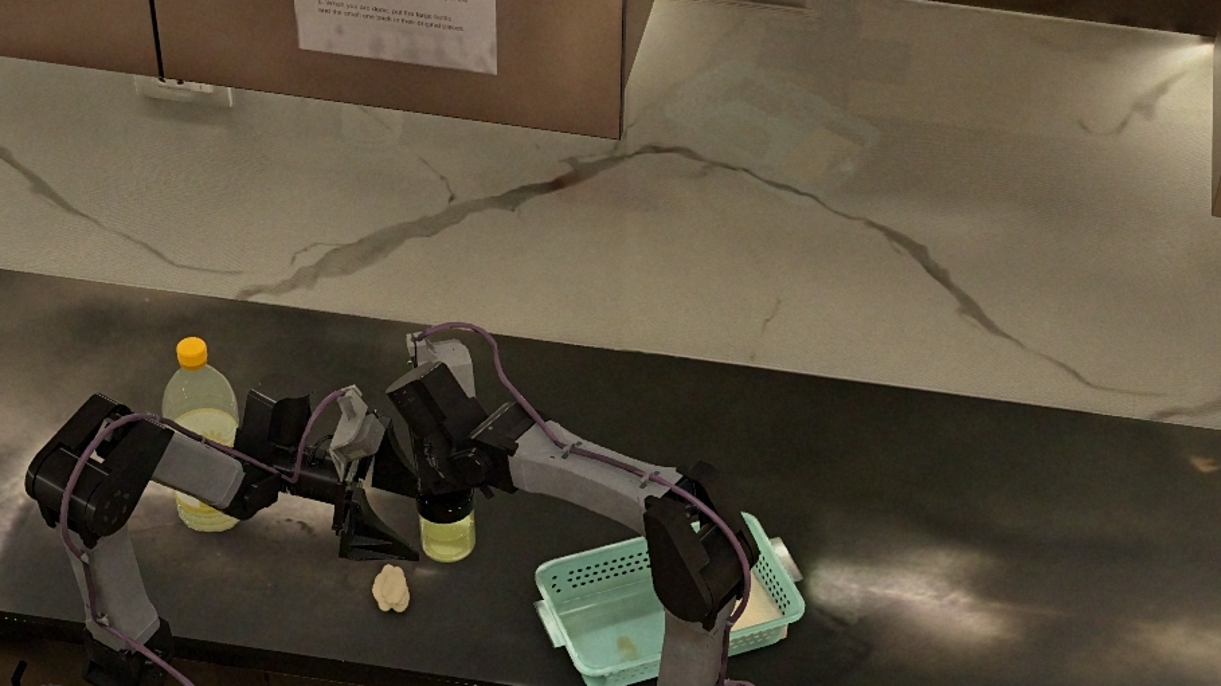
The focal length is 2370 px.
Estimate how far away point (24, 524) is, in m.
2.820
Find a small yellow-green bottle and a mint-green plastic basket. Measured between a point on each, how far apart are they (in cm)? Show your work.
Small yellow-green bottle: at (450, 548), depth ≈ 264.7 cm
Mint-green plastic basket: at (605, 610), depth ≈ 274.8 cm
Difference across the image ≈ 18.7 cm
Depth difference = 274.8 - 264.7 = 10.1 cm
Total distance = √(difference across the image² + depth difference²) = √(18.7² + 10.1²) = 21.3 cm
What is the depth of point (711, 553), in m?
2.262
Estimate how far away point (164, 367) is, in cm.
303.2
